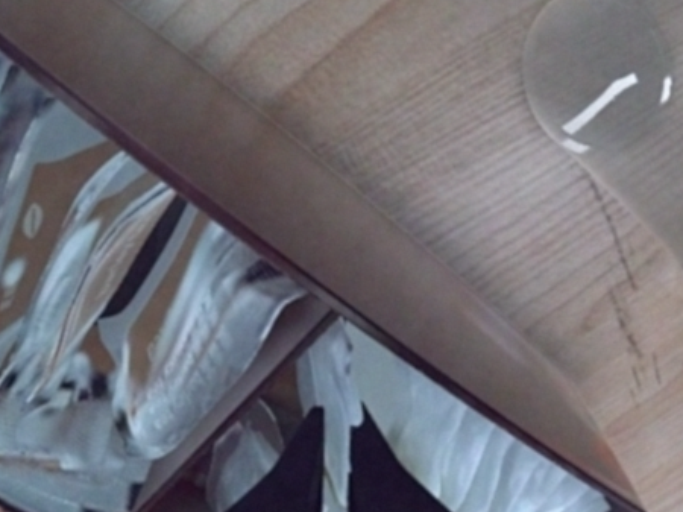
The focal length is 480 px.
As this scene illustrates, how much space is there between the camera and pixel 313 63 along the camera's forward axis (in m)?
0.108

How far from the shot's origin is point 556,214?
123 mm

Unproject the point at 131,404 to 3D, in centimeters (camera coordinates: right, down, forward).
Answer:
(-5.4, 3.8, 11.1)

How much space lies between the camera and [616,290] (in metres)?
0.133

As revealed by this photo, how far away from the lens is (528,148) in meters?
0.116

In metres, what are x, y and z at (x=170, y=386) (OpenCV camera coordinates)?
(-0.039, 0.029, 0.101)

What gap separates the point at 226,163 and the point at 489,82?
0.073m

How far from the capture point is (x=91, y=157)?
0.268 ft

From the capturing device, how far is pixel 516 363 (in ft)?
0.328

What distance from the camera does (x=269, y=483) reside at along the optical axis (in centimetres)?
7.1

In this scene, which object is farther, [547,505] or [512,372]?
[547,505]

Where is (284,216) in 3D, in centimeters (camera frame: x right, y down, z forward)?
(-0.8, -0.6, 6.8)

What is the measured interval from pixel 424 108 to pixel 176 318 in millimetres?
77

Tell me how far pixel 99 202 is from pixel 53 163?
0.011m

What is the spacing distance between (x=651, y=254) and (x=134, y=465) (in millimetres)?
165

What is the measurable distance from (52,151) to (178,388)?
5.7cm

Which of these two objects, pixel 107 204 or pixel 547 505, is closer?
pixel 107 204

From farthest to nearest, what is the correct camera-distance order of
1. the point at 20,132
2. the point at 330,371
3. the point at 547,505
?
the point at 547,505, the point at 330,371, the point at 20,132

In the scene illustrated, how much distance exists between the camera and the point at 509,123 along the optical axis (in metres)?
0.113

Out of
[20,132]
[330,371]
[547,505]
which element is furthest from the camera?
[547,505]

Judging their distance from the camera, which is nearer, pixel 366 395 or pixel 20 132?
pixel 20 132

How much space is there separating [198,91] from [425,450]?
0.095 metres

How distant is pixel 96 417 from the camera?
0.113 meters
